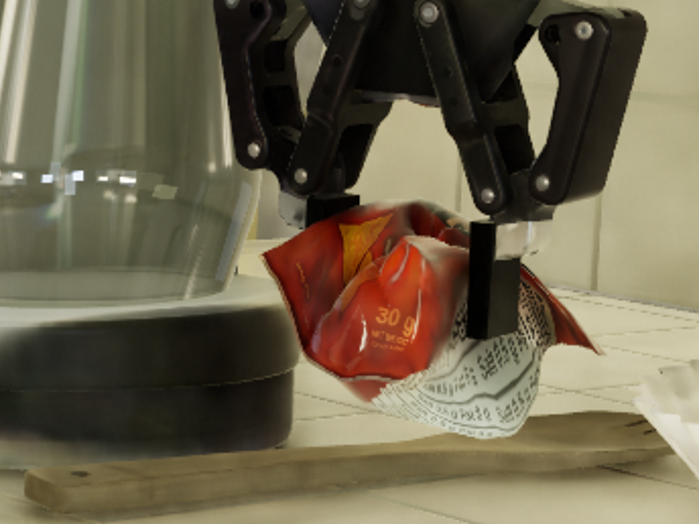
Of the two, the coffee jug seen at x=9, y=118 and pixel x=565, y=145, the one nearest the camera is pixel x=565, y=145.
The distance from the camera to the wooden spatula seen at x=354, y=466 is 37.3 inches.
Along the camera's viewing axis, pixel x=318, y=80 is 32.9 inches out.
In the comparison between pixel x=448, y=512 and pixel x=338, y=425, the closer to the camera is pixel x=448, y=512.
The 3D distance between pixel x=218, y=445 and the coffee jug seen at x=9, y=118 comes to 5.4 inches.
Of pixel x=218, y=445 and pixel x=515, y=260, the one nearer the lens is pixel x=515, y=260.
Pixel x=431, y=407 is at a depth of 32.0 inches.
